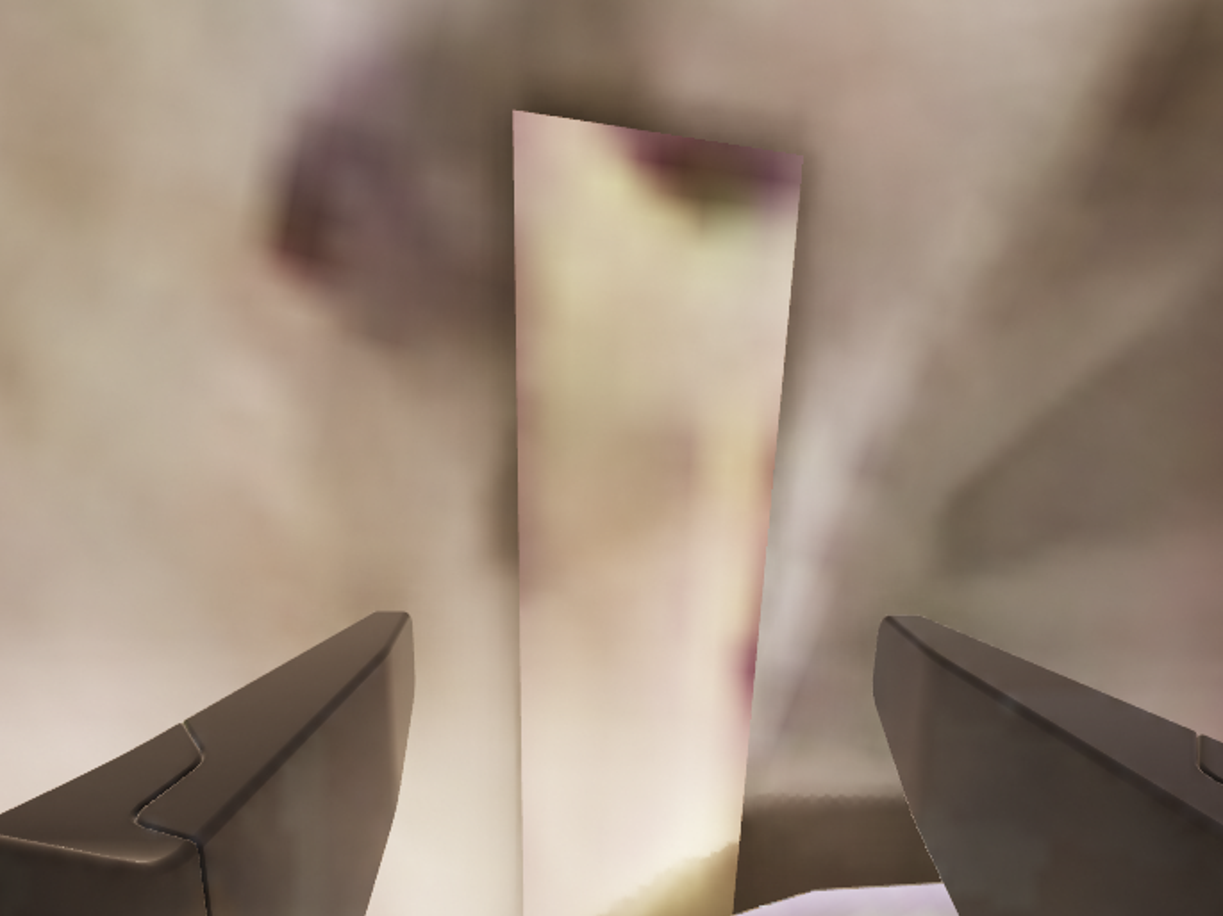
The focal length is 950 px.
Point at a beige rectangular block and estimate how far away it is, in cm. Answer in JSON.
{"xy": [620, 429], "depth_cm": 10.8}
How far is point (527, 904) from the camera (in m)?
0.128
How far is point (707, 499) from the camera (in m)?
0.110
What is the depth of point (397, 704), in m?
0.097
